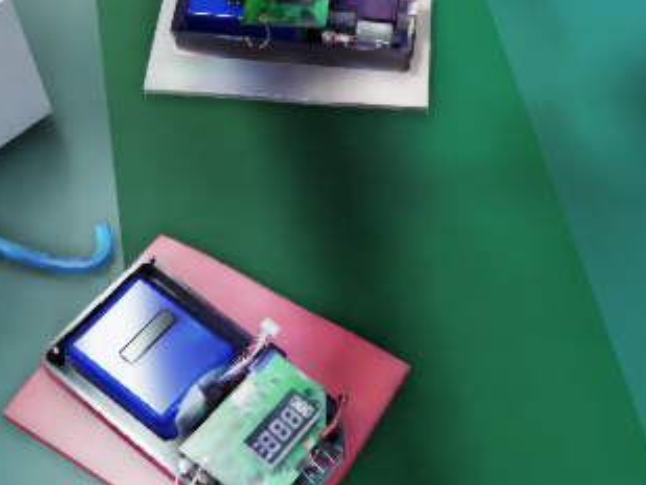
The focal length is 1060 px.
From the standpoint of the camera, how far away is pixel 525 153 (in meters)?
0.869

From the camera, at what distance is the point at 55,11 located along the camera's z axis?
0.943 meters

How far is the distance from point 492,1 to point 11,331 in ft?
1.593

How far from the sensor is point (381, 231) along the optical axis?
0.836 metres

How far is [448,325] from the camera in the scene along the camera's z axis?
797 mm

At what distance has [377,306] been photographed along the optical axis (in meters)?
0.806

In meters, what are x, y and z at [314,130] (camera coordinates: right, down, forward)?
(-0.006, -0.092, 0.882)

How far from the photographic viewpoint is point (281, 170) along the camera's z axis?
86.4 centimetres

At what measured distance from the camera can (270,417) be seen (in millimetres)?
704

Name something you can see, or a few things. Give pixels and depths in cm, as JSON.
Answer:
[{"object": "green circuit board", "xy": [247, 440], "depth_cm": 69.7}]

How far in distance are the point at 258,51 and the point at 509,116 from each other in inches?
8.58

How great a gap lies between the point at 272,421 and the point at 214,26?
35.5cm

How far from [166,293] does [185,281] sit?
45 millimetres

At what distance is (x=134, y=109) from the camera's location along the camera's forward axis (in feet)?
2.930

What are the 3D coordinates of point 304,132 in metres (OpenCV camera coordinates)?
(-0.015, -0.091, 0.881)
